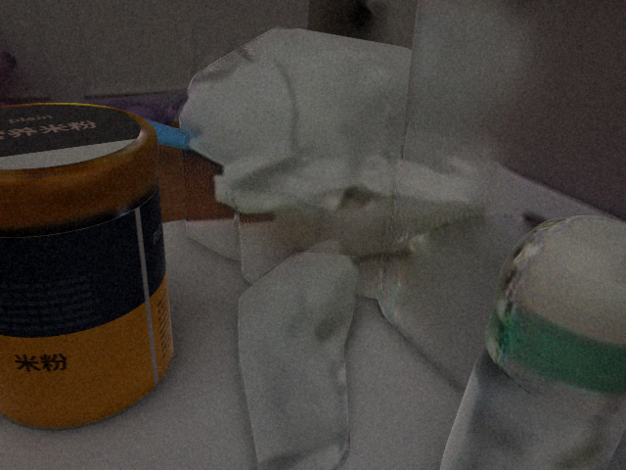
Next: the spot at pixel 566,30 or the crumpled wipe at pixel 288,390, which is closer to the camera? The spot at pixel 566,30 is closest.
Depth estimate for the spot at pixel 481,375, please. I'd estimate 239 millimeters.
Who's closer to the camera, the spot at pixel 519,344 or the spot at pixel 572,211? The closer one is the spot at pixel 519,344.
how far is it the crumpled wipe at pixel 288,390 to the spot at pixel 6,399 About 175 millimeters apart.
